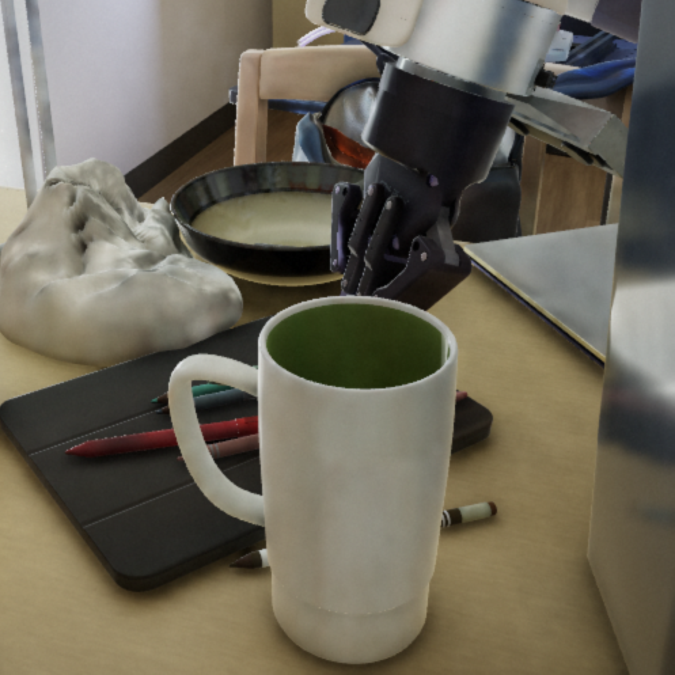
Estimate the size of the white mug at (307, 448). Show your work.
Real span ≈ 15.6 cm
Edges: (294, 642), (318, 298)
Span in pixels = √((318 - 294)² + (642 - 298)²) = 345 px
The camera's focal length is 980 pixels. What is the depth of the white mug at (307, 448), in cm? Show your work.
Depth = focal length · real span / span in pixels = 980 · 15.6 / 345 = 44.3 cm
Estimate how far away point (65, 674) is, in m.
0.441
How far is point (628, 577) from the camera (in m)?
0.427
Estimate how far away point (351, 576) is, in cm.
41.6
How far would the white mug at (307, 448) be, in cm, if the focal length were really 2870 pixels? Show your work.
Depth = focal length · real span / span in pixels = 2870 · 15.6 / 345 = 129.8 cm
